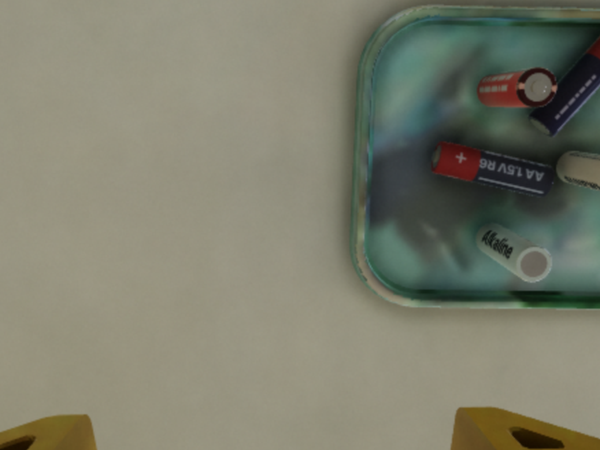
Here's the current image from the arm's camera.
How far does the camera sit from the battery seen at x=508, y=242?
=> Approximately 253 mm.
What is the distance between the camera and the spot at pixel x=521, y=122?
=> Roughly 278 mm from the viewpoint.
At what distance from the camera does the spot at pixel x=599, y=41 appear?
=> 265 mm from the camera.
